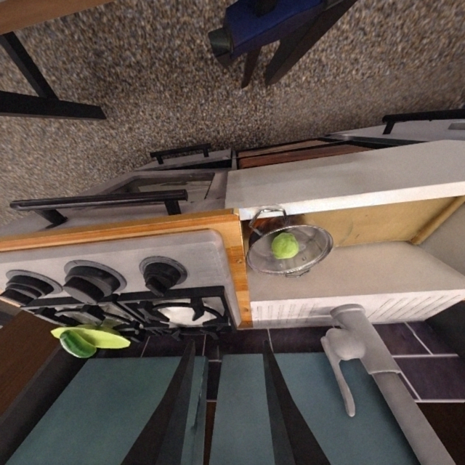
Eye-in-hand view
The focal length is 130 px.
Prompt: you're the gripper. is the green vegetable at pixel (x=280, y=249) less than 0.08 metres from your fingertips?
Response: No.

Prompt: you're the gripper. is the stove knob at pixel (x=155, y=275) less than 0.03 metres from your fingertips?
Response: No.

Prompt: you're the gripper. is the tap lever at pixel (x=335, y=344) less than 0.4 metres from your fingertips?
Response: Yes.

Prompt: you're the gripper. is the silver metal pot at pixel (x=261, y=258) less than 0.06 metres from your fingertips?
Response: No.

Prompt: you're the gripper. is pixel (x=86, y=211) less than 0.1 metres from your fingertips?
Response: No.

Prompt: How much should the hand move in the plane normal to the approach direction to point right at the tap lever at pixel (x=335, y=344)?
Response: 0.147 metres right / 0.102 metres down.

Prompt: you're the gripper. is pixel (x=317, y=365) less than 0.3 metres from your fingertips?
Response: Yes.

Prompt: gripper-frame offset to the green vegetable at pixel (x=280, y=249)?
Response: 0.057 metres right / 0.040 metres up / 0.074 metres forward.

